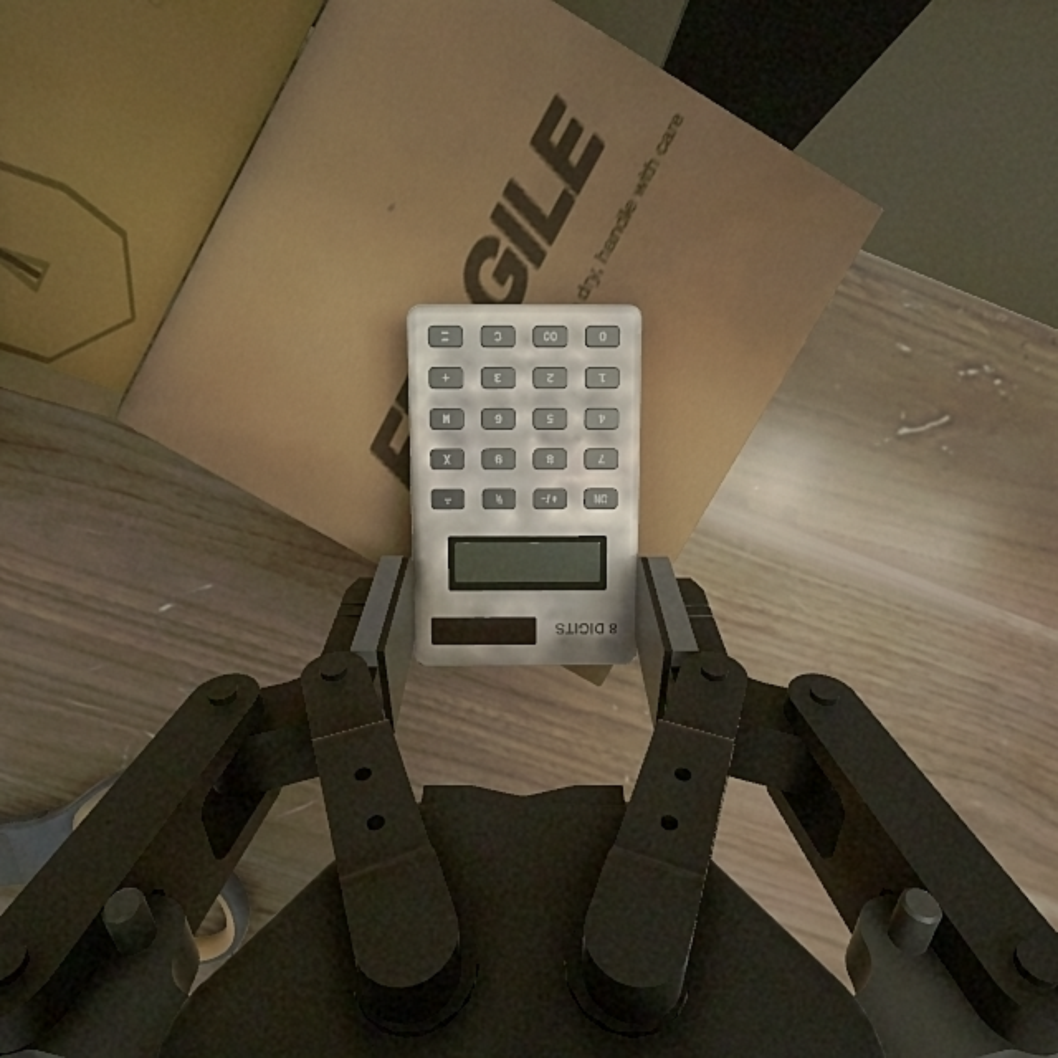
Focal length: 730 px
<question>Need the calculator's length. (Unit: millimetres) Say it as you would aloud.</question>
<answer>Eighty-five millimetres.</answer>
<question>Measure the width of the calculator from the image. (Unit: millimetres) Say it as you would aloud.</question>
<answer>Fifty-four millimetres.</answer>
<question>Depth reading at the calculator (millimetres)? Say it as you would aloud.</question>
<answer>One hundred seventy-four millimetres.</answer>
